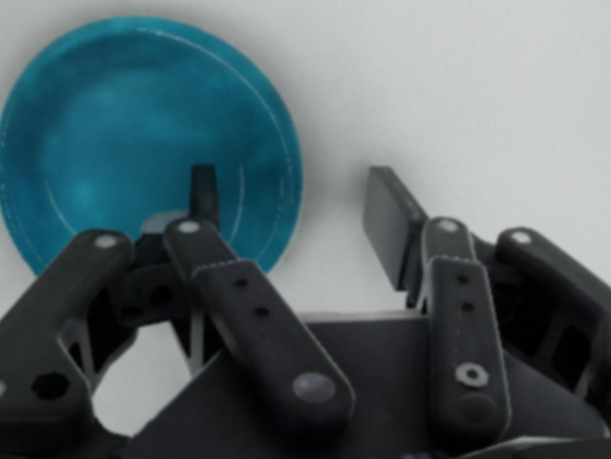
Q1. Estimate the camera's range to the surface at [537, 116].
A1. 18.0 cm

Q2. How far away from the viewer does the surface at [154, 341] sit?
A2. 20.6 cm

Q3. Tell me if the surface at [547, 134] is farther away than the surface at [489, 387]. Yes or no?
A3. yes

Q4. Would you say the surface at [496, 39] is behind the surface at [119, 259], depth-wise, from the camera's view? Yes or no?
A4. yes

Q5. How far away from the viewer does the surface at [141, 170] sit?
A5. 16.9 cm

